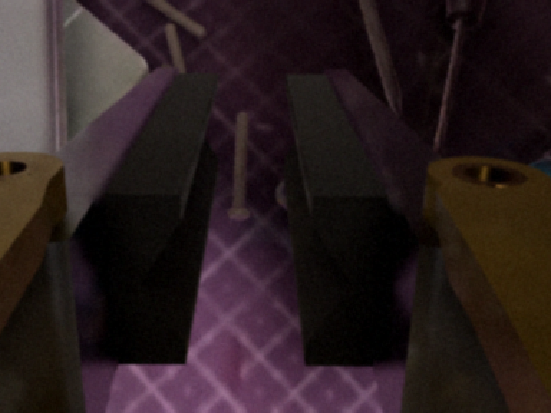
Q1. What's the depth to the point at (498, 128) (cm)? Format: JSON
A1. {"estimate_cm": 14.7}

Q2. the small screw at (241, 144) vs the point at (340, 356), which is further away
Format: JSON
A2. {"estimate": "small screw at (241, 144)"}

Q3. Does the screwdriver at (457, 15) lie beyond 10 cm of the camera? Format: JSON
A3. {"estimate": true}

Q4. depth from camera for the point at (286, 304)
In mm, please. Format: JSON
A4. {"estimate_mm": 135}

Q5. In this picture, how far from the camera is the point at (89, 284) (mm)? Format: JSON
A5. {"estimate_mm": 60}

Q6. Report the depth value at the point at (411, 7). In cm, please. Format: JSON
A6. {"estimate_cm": 15.5}

